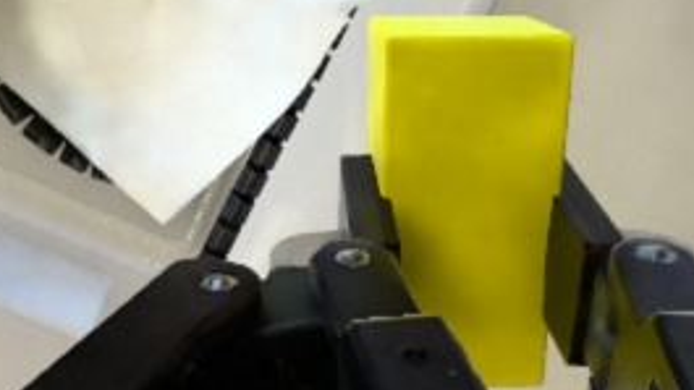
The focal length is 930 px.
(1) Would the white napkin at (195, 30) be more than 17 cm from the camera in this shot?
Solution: yes
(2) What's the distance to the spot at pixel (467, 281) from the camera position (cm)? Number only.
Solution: 15.4
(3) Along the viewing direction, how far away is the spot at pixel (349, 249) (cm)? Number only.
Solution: 12.6
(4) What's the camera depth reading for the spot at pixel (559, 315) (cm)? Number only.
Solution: 14.8
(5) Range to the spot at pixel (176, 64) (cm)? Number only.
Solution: 33.9
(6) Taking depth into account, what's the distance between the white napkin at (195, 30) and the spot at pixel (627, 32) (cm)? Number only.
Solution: 16.5
